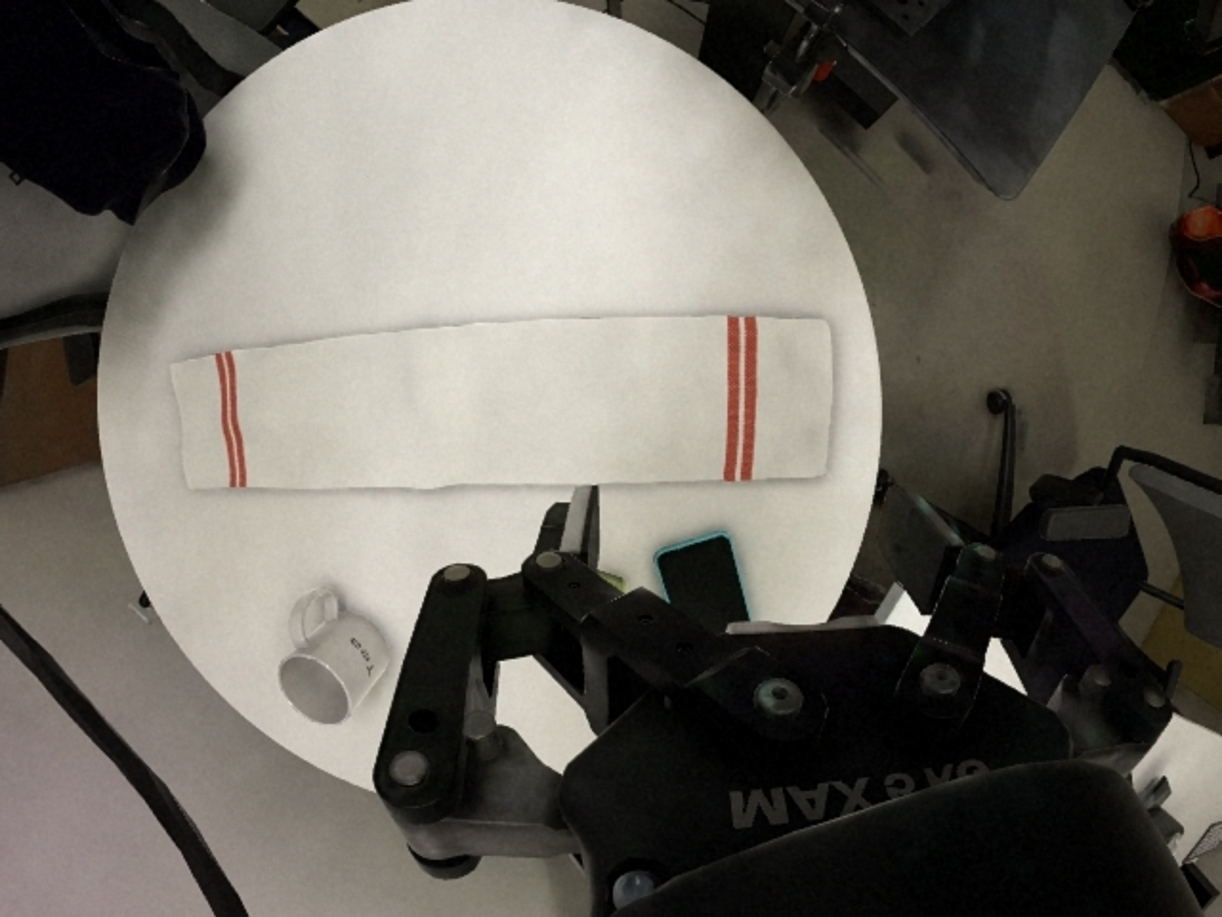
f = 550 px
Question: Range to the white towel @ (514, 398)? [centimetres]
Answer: 46.1 cm.

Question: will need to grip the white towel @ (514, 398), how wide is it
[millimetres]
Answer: 141 mm.

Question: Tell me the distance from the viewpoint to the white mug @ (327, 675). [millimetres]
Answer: 496 mm.

